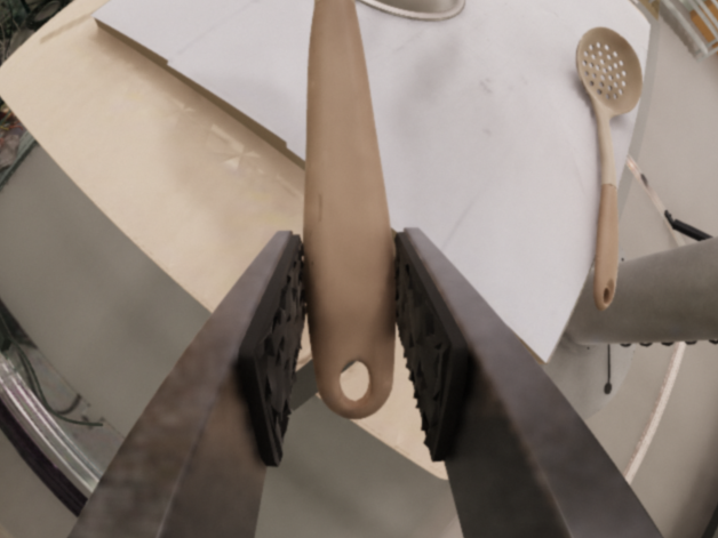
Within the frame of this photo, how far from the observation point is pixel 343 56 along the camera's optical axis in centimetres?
8.8

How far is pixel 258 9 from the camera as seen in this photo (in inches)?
9.76

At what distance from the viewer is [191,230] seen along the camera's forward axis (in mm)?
227

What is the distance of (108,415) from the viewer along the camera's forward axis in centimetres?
67.7

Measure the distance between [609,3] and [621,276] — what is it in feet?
1.642

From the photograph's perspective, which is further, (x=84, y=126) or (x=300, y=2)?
(x=300, y=2)

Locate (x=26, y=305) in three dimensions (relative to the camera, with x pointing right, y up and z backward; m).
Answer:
(-0.867, -0.082, -0.663)

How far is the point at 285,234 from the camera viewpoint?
0.085m

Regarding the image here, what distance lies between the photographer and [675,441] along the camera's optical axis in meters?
1.093

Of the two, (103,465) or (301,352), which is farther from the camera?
(103,465)

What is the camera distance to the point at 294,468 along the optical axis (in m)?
0.761

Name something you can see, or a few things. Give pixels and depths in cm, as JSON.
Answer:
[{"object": "skimmer spoon", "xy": [604, 283], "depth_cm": 25.6}]

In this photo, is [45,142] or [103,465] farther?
[103,465]

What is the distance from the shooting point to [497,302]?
244mm

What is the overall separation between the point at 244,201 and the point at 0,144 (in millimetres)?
1138

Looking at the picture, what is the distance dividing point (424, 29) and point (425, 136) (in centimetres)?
12.6

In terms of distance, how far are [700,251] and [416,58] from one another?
1.599 feet

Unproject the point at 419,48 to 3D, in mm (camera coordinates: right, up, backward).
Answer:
(53, 192, -274)
